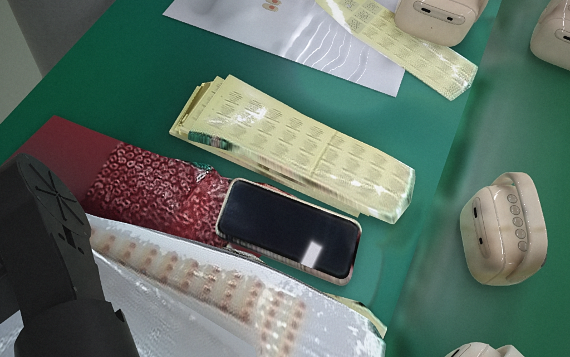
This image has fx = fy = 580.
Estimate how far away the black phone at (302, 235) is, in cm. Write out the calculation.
Actual size ≈ 16.6 cm
Edges: (222, 206), (356, 255)
Size in the image = √((356 − 222)² + (255 − 206)²) = 143 px
Depth = focal length × actual size ÷ size in the image = 580 × 16.6 ÷ 143 = 67.3 cm
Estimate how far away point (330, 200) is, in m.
0.717
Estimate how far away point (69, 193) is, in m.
0.429
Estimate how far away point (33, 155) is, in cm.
70.9
